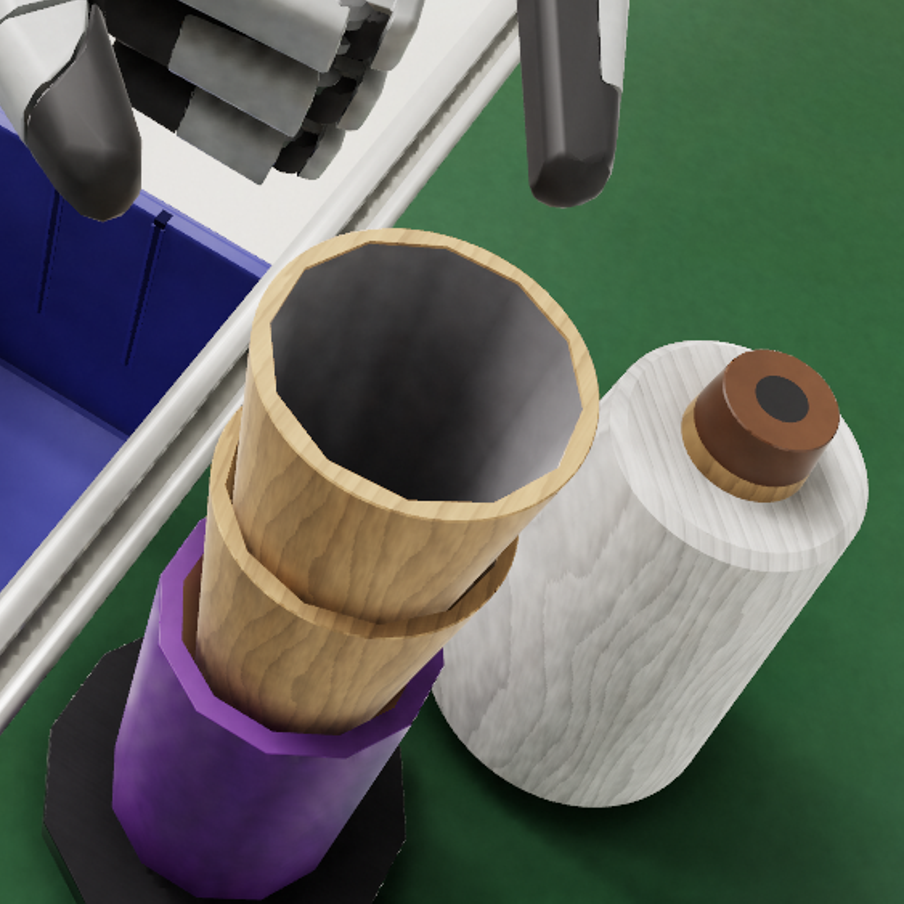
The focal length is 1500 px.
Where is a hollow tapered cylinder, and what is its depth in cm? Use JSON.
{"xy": [358, 514], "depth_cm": 20.4}
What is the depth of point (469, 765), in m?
0.38
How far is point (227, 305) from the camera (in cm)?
54.6
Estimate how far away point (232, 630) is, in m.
0.25
